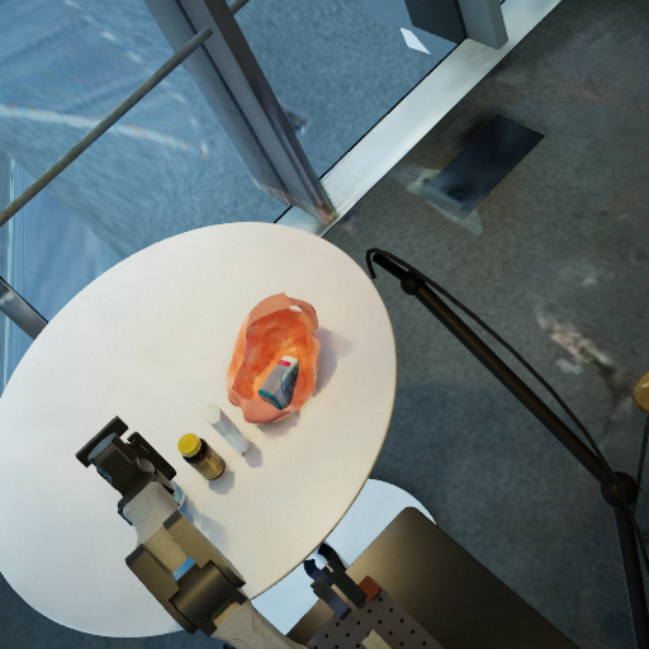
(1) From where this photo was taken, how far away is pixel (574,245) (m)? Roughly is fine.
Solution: Roughly 3.0 metres from the viewpoint.
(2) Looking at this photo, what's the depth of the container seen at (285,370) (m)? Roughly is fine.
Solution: About 1.7 metres from the camera.
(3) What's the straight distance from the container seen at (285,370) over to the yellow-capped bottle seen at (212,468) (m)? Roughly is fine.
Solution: Best guess: 0.2 metres.
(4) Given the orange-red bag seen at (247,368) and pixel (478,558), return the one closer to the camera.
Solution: The orange-red bag seen at (247,368) is closer.
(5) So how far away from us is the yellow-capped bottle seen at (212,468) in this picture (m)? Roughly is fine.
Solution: That's 1.7 metres.
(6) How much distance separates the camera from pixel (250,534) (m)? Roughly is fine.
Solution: Roughly 1.6 metres.
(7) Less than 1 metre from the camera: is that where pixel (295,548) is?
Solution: no
